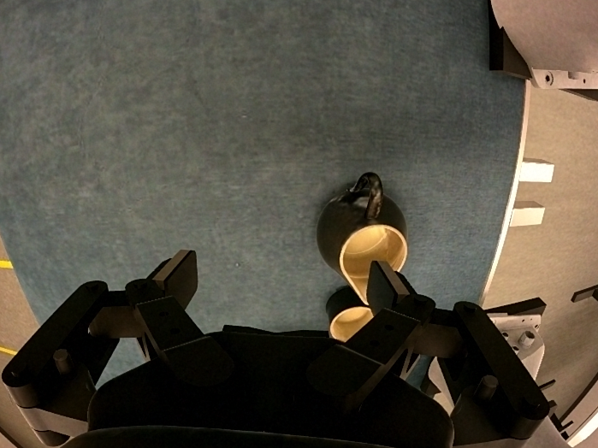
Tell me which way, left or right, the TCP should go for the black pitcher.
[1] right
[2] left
1

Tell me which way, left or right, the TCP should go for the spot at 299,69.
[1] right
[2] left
1

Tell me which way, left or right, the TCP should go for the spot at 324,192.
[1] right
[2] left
1

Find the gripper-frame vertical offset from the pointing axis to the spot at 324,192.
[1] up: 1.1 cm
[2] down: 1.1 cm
1

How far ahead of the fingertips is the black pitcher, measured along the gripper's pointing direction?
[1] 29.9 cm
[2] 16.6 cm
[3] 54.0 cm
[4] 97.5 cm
2

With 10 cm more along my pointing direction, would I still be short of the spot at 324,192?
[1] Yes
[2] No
1

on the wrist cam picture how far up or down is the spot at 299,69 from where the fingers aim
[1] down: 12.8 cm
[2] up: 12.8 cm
2

